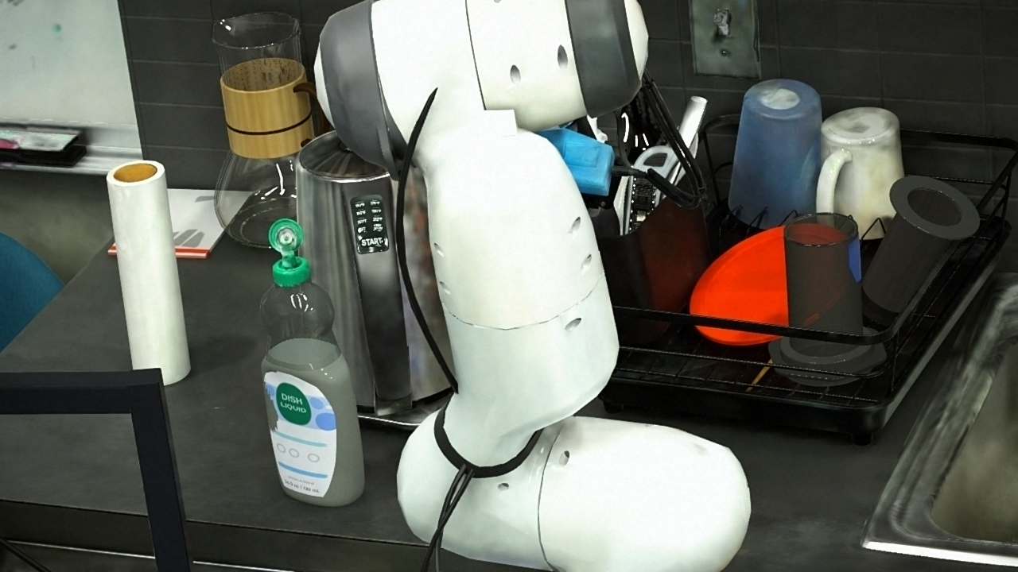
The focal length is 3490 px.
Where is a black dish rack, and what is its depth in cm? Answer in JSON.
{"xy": [767, 329], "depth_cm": 291.8}
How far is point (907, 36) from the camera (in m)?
3.216
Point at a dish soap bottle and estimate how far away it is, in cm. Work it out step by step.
Pixel: (314, 466)
Edge pixels: (283, 218), (325, 506)
Apparent size = sqrt((325 - 283)**2 + (506 - 218)**2) = 291 px
True size ~ 25.1 cm
Distance from the camera = focal length * true size / apparent size = 3490 * 25.1 / 291 = 301.0 cm
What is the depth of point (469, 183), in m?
2.242
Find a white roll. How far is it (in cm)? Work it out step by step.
Pixel: (145, 248)
Edge pixels: (120, 277), (177, 269)
Apparent size = sqrt((177 - 120)**2 + (277 - 269)**2) = 58 px
True size ~ 5.2 cm
Distance from the camera = focal length * true size / apparent size = 3490 * 5.2 / 58 = 312.9 cm
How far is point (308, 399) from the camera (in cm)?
292.3
